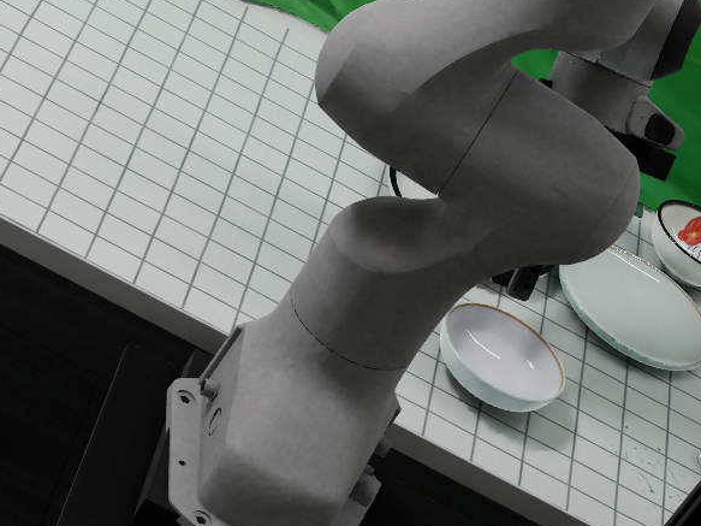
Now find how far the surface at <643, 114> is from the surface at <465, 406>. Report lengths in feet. 1.0 feet
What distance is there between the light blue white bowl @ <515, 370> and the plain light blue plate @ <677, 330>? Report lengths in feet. 0.9 feet
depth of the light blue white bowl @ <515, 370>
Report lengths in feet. 7.2 feet
